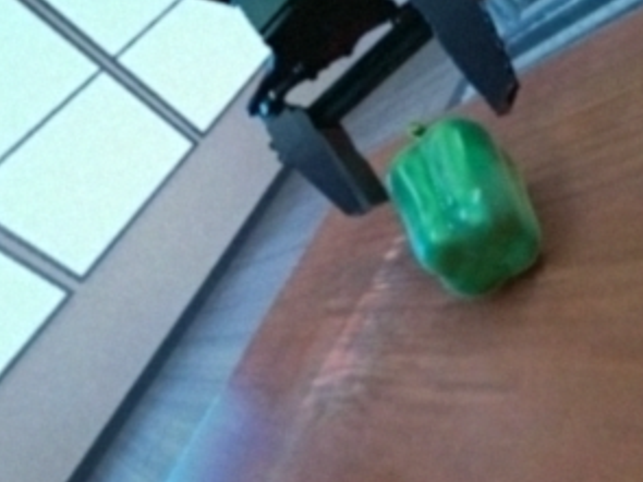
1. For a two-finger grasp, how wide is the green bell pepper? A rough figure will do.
Approximately 0.04 m.
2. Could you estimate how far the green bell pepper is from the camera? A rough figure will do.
Approximately 0.14 m.
